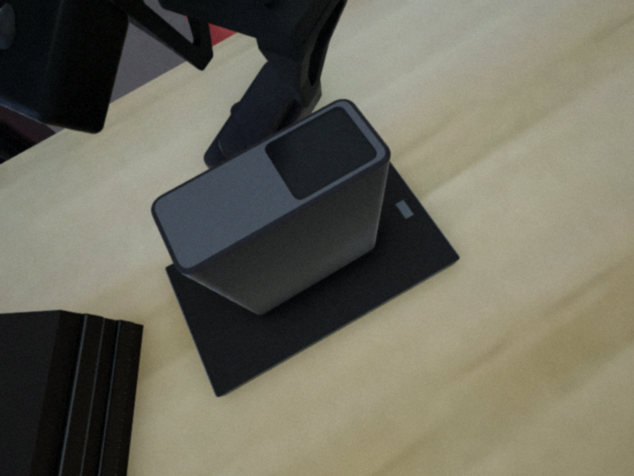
Question: Give the depth of the dark grey power bank near (x=305, y=235) relative to the camera.
1) 23.3cm
2) 14.6cm
Answer: 2) 14.6cm

Question: Along the optical axis, what's the offset from the surface at (x=257, y=2) to the surface at (x=81, y=416)?
1) 2.0cm
2) 1.0cm
3) 8.4cm
4) 4.1cm
Answer: 4) 4.1cm

Question: Please verify whether the lens is less than 7cm from the surface at (x=5, y=439).
1) No
2) Yes
Answer: 1) No

Question: The surface at (x=81, y=416) from the surface at (x=107, y=419), distance?
Answer: 2.1cm

Question: Where along the depth axis is the surface at (x=367, y=169), counting from the camera?
1) 6.8cm
2) 3.6cm
3) 12.8cm
4) 24.1cm
Answer: 3) 12.8cm

